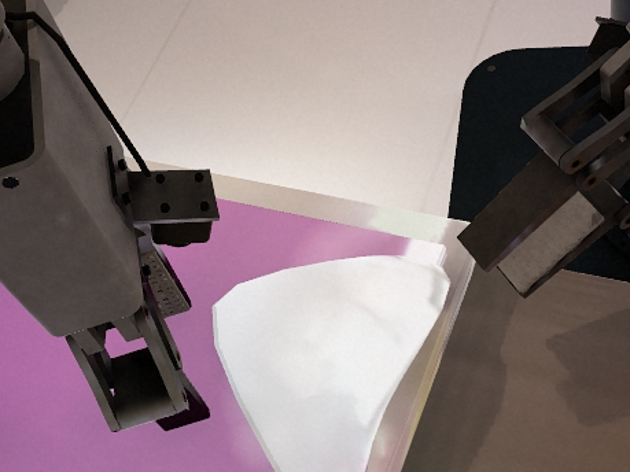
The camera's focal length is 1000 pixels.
Question: I'm trying to tell which is farther from the camera, the spot at pixel [73, 254] or the white curved sheet near [288, 349].
Answer: The white curved sheet near [288, 349]

Question: Which is nearest the camera out of the spot at pixel [239, 257] and the spot at pixel [125, 196]?
Answer: The spot at pixel [125, 196]

Question: checking depth order, the spot at pixel [30, 454] or the spot at pixel [0, 260] nearer the camera?
Answer: The spot at pixel [0, 260]

